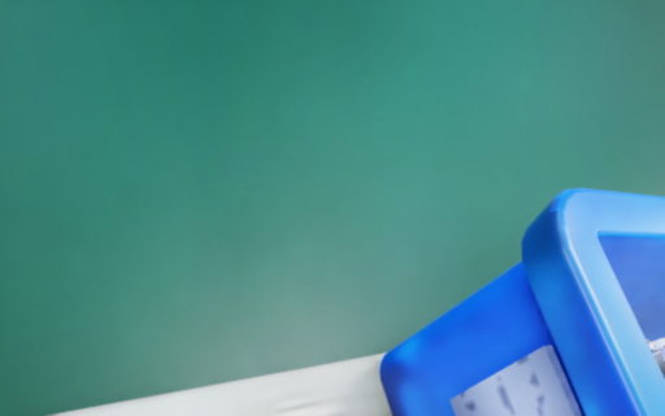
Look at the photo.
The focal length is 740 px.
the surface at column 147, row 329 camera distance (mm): 350
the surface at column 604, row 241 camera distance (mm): 318
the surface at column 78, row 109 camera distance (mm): 399
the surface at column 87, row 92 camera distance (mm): 408
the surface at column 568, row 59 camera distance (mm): 743
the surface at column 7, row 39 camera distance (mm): 400
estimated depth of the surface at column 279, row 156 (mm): 458
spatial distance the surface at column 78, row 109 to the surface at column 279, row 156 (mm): 121
